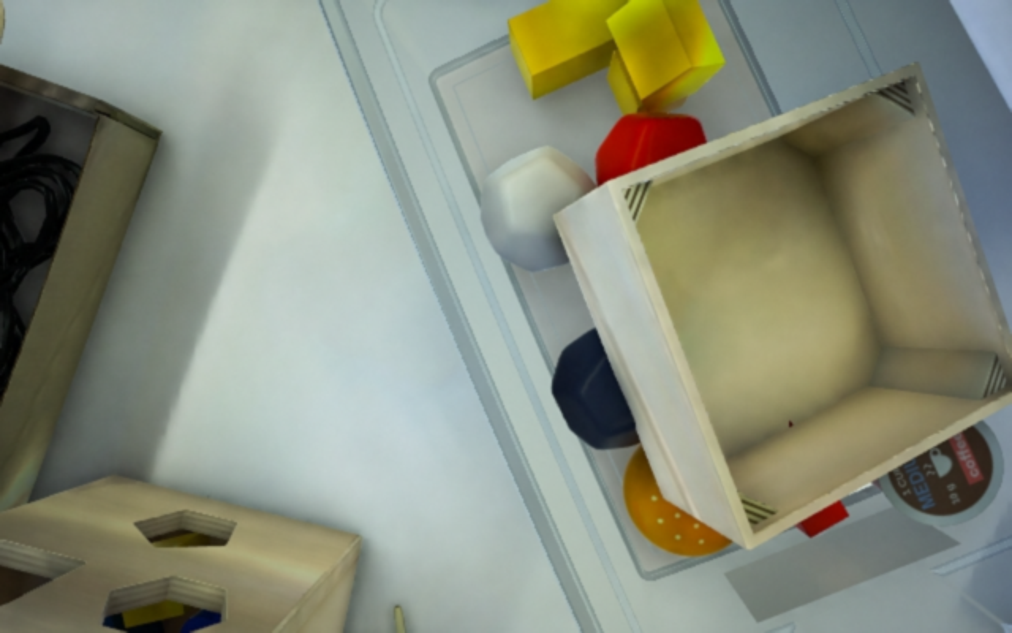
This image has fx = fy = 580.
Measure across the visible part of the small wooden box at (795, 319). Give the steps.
True size: about 14.1 cm
Endpoints: (621, 387), (981, 248)
Size in pixels = sqrt((981 - 621)^2 + (387 - 248)^2) = 386 px
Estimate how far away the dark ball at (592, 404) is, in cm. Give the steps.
True size: about 5.0 cm
Endpoints: (567, 345), (611, 449)
Size in pixels = sqrt((611 - 567)^2 + (449 - 345)^2) = 113 px
Depth = focal length * true size / size in pixels = 580 * 5.0 / 113 = 25.7 cm
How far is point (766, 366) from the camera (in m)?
0.26
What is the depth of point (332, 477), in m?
0.31
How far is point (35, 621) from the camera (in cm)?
18.5
